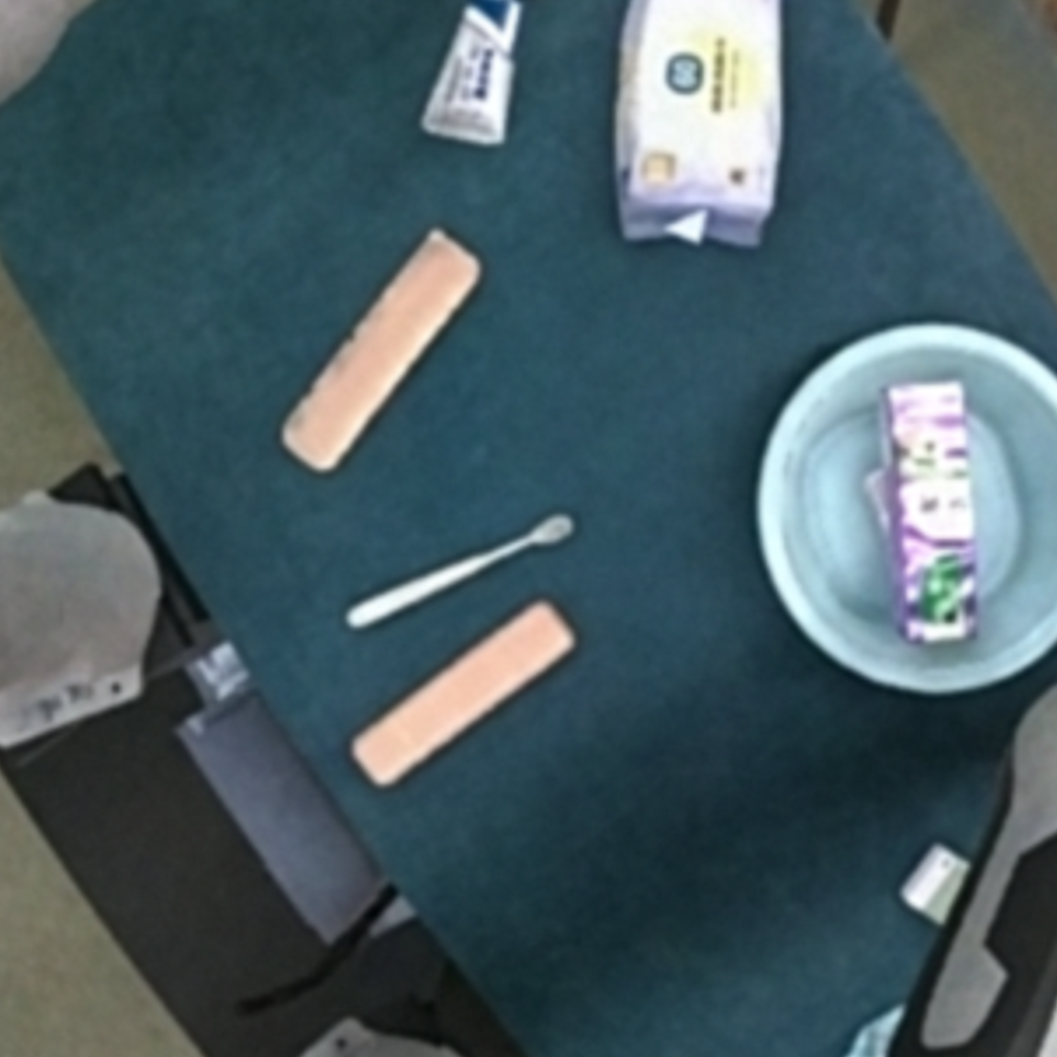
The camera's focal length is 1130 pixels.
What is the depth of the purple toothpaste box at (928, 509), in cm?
79.9
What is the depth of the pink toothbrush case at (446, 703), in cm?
87.6
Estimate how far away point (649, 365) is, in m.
0.831
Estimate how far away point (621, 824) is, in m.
0.878
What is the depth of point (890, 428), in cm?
77.2
